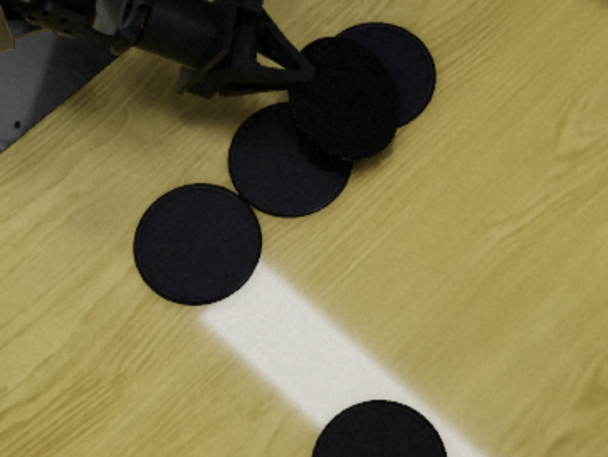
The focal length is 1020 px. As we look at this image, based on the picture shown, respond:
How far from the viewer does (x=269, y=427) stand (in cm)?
86.5

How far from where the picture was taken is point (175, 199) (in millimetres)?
935

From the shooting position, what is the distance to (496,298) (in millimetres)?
886

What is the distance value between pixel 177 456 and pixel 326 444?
0.125 metres

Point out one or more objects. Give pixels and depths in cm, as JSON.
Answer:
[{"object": "black coaster", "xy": [351, 103], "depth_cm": 91.1}]

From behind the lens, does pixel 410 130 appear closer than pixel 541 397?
No

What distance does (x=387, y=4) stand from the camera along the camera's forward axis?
989 mm

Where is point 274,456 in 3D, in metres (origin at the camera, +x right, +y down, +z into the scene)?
(-0.024, 0.190, 0.857)

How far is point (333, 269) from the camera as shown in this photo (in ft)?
2.973

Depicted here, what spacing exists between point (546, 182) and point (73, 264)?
430 mm

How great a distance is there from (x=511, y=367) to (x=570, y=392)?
54mm

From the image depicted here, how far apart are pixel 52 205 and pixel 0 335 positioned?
0.405ft

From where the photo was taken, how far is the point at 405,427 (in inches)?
33.53

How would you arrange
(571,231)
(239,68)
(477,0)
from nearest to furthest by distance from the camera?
1. (239,68)
2. (571,231)
3. (477,0)

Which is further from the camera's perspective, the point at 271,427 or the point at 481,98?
the point at 481,98

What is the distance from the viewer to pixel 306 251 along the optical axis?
0.914 m

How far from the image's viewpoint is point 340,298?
89.7cm

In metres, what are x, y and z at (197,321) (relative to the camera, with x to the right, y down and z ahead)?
(-0.092, 0.081, 0.901)
